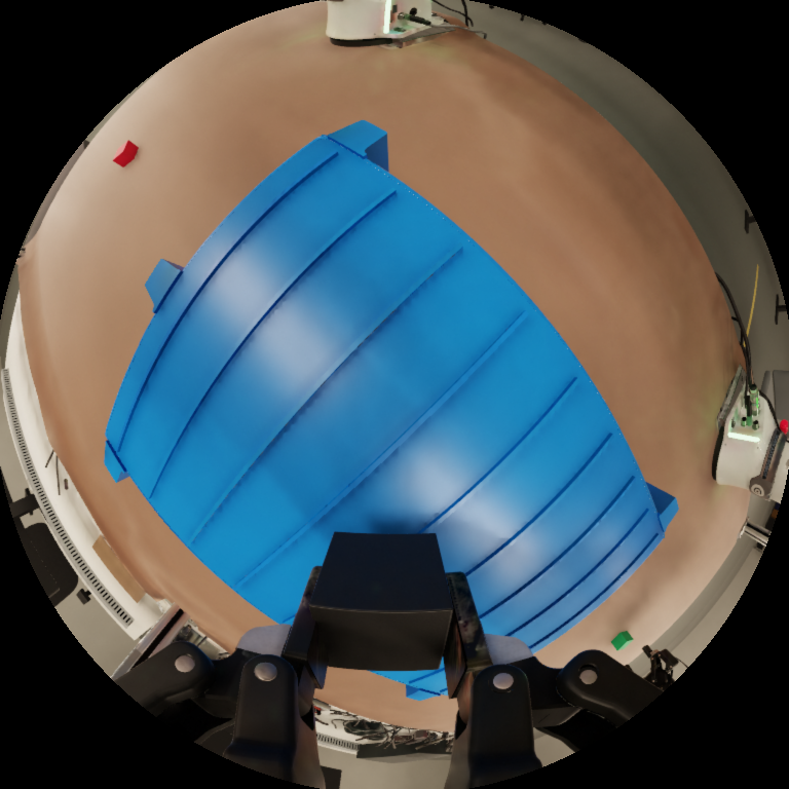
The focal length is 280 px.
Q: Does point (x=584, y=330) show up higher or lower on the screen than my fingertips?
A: higher
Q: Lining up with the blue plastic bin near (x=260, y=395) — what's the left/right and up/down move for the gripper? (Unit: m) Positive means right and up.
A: (-0.049, 0.062)
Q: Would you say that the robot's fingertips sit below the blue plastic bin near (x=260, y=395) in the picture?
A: yes
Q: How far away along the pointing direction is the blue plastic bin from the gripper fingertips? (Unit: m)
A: 0.030
